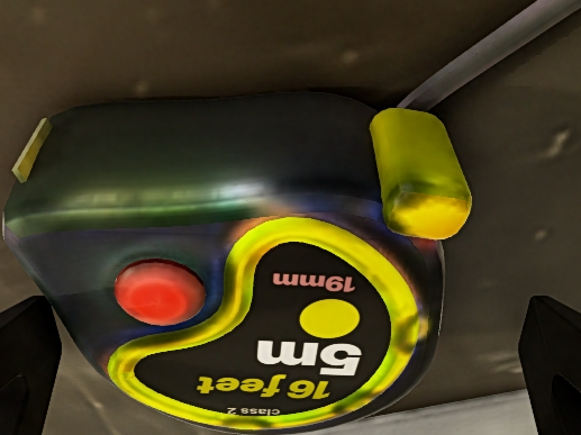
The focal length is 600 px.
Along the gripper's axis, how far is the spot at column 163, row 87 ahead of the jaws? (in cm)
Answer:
2.3 centimeters
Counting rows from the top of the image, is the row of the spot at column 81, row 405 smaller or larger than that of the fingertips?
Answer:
larger
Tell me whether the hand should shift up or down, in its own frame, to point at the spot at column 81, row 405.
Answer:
down
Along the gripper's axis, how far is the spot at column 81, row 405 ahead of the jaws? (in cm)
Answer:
3.9 centimeters
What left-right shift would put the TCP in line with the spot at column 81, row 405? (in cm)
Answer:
left: 6.4 centimeters
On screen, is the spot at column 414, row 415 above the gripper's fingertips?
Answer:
no
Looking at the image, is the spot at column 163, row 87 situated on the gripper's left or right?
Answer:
left
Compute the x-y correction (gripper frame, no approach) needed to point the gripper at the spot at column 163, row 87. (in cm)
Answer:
left: 2.4 centimeters; up: 3.8 centimeters
